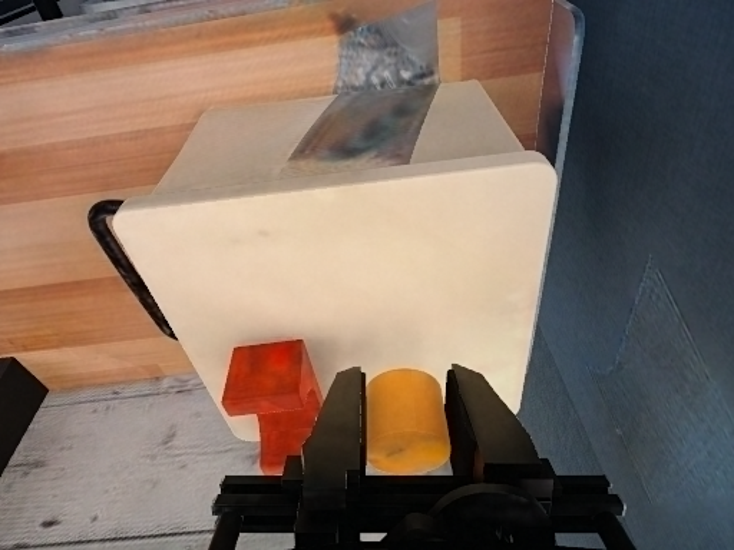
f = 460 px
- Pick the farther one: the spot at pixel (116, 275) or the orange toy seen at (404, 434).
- the spot at pixel (116, 275)
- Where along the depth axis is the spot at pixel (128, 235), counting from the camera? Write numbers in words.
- sixteen centimetres
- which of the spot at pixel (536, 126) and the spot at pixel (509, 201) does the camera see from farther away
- the spot at pixel (536, 126)
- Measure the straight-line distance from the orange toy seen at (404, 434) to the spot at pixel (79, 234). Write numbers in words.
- twenty-five centimetres
